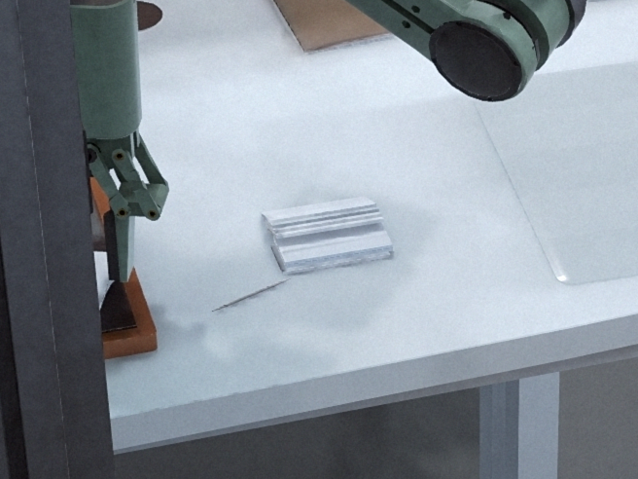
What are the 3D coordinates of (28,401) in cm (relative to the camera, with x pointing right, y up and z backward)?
(-11.4, -6.3, -96.3)

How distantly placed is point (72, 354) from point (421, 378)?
0.542 metres

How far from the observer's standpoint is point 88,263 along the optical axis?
1.033 metres

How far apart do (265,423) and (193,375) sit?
3.49 inches

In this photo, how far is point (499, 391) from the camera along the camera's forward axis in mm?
2395

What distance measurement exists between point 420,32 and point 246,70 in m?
0.458

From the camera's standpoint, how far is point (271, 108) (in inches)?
72.21

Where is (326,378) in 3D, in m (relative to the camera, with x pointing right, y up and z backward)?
(0.005, -0.088, -1.546)

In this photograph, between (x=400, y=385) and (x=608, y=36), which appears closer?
(x=400, y=385)

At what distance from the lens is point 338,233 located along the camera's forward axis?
1.669m

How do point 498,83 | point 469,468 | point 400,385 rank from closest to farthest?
point 498,83
point 400,385
point 469,468

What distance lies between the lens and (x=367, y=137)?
179.2 cm

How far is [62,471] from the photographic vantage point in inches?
38.78

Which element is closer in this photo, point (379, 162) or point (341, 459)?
point (379, 162)

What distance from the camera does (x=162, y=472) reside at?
2667 millimetres

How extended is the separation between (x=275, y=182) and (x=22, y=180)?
0.837 meters

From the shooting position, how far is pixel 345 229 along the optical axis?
65.87 inches
